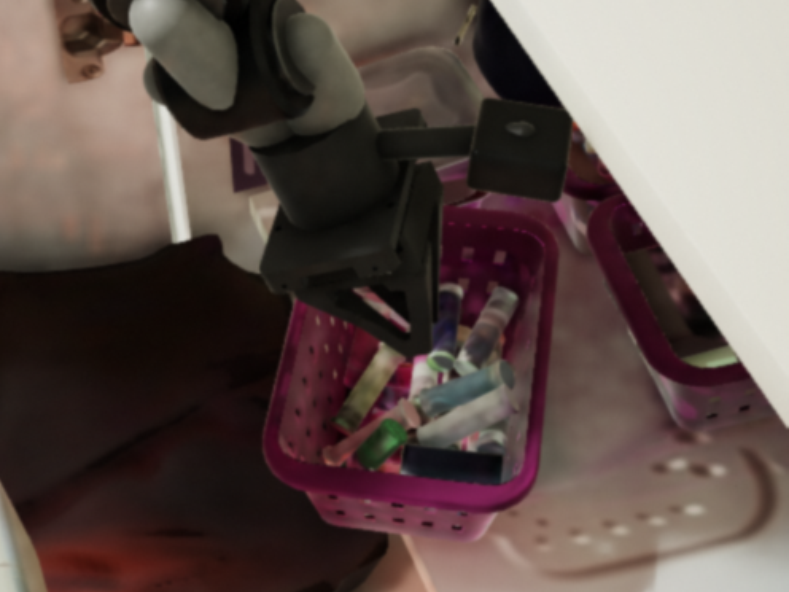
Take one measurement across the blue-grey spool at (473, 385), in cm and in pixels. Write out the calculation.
Real size ~ 5.3 cm
Opposite edges: (420, 405), (512, 372)
Size in pixels = sqrt((512 - 420)**2 + (405 - 372)**2) = 98 px
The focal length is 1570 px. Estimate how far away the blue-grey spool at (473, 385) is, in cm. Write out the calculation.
Depth = focal length * real size / size in pixels = 1570 * 5.3 / 98 = 84.9 cm
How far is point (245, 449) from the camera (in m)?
0.878
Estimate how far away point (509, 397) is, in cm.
81.0
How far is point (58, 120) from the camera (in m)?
0.900
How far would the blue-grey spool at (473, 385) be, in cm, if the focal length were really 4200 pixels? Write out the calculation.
Depth = focal length * real size / size in pixels = 4200 * 5.3 / 98 = 227.1 cm
